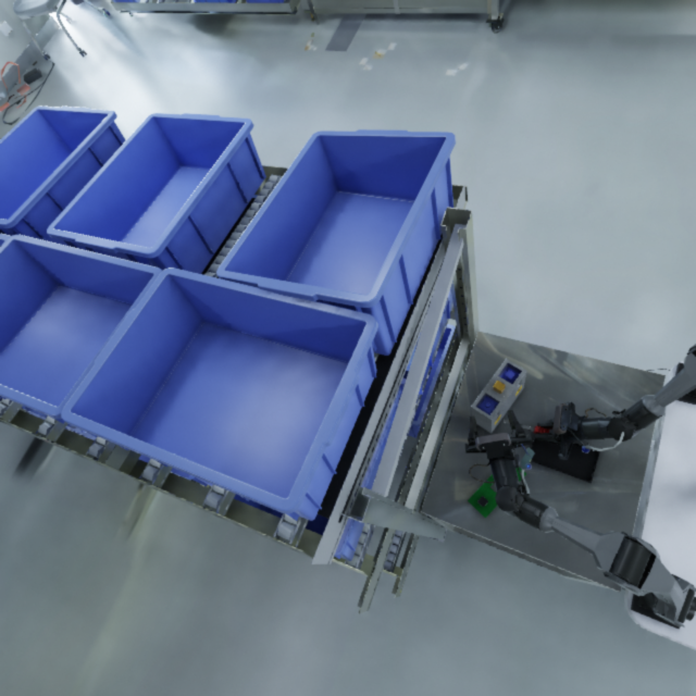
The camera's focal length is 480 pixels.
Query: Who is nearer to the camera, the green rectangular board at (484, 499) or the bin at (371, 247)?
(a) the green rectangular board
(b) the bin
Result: (b)
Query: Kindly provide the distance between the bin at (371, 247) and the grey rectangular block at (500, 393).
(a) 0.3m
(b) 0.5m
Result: (b)
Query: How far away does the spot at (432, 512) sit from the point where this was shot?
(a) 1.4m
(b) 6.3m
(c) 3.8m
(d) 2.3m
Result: (a)
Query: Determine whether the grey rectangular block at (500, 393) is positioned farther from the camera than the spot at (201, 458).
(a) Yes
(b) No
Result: (a)
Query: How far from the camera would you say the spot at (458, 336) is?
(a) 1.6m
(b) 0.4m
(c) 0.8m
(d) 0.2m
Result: (a)
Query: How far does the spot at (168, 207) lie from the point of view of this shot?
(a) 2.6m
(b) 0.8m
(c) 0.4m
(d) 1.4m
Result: (d)
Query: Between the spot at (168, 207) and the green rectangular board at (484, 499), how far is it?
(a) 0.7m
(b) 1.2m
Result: (b)
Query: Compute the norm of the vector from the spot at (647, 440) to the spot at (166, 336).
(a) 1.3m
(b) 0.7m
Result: (a)
